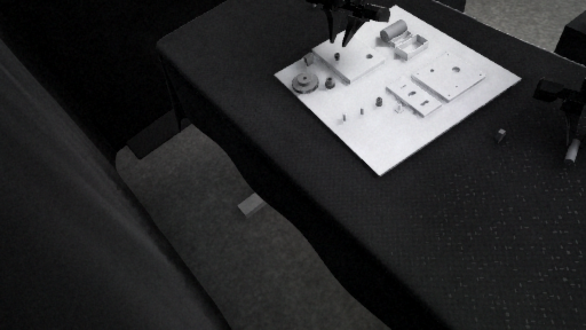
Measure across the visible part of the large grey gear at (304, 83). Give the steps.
Actual size ≈ 6.3 cm
Edge pixels: (292, 83), (319, 83)
Size in the image = 319 - 292 = 27 px
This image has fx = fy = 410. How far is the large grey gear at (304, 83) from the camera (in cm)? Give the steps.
Distance = focal length * actual size / size in the image = 410 * 6.3 / 27 = 95.7 cm
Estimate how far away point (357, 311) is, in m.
1.404
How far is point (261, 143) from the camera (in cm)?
86.6
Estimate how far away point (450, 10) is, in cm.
103.0
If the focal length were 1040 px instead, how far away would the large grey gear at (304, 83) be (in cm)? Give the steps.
Distance = focal length * actual size / size in the image = 1040 * 6.3 / 27 = 242.7 cm
